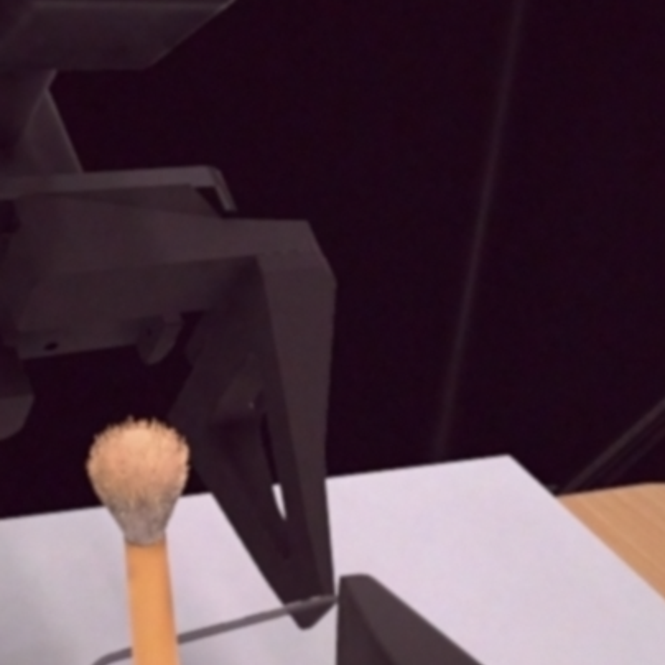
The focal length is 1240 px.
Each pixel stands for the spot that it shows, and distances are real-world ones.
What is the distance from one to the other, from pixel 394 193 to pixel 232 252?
109.1 cm

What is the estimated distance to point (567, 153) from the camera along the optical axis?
1.518 metres

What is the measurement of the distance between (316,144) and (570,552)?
2.960 ft

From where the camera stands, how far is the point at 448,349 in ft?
4.867

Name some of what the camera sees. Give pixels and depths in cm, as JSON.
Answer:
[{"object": "makeup brush", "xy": [122, 474], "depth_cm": 16.6}]

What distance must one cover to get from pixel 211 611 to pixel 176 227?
0.541 feet

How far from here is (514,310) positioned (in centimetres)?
160.9

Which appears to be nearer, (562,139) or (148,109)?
(148,109)

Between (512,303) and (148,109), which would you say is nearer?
(148,109)

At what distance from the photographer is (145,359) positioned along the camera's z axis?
0.328m

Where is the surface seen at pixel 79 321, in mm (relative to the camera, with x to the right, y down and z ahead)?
(-56, -2, 270)

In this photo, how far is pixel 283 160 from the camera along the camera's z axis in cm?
130.7

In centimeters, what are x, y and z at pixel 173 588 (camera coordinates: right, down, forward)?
(-5.2, 8.5, 40.4)

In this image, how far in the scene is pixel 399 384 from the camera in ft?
4.819

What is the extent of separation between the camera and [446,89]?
1305 millimetres

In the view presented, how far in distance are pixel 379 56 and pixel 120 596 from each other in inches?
38.02

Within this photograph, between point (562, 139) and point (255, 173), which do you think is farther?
point (562, 139)

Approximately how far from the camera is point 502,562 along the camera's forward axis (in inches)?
17.52
